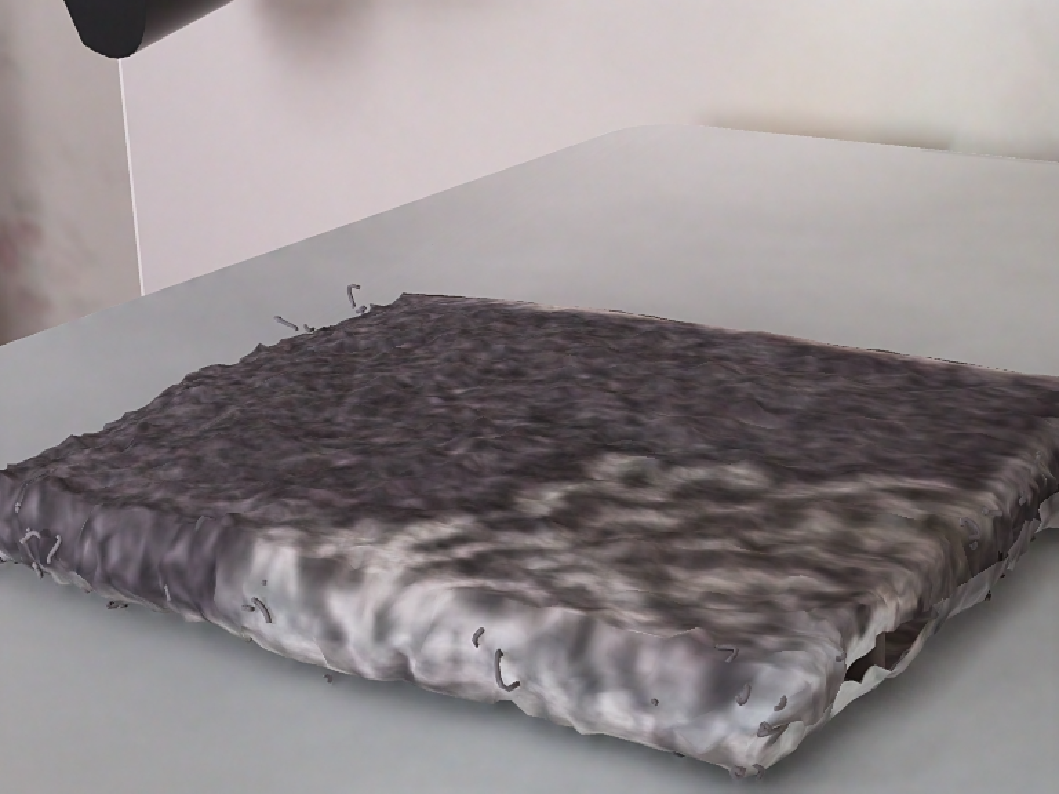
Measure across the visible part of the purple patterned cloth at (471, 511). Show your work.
True span ≈ 20.1 cm
Opposite edges: (52, 447), (989, 592)
Span in pixels = sqrt((989 - 52)^2 + (592 - 447)^2) = 948 px
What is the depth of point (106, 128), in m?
1.167
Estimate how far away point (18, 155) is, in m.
1.211
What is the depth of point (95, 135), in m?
1.173
